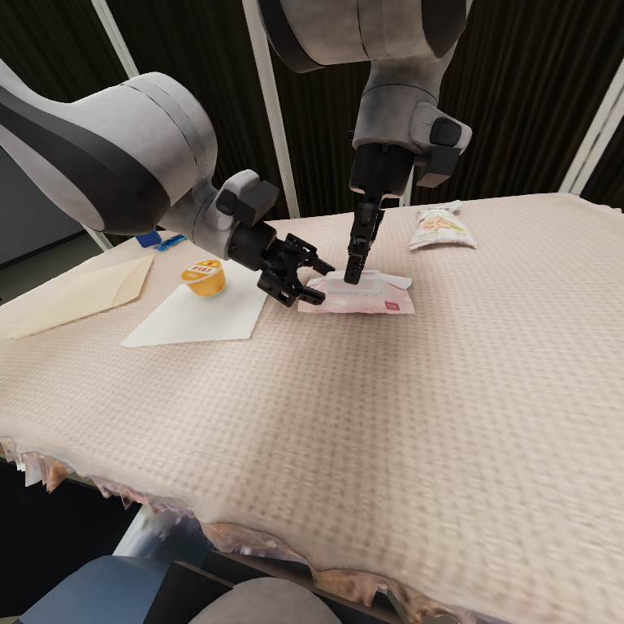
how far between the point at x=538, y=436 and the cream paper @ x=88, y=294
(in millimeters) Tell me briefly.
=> About 832 mm, straight-line.
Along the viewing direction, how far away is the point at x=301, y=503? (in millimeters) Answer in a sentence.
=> Its depth is about 176 mm.
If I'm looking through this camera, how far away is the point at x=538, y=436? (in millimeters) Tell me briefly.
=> About 182 mm from the camera.
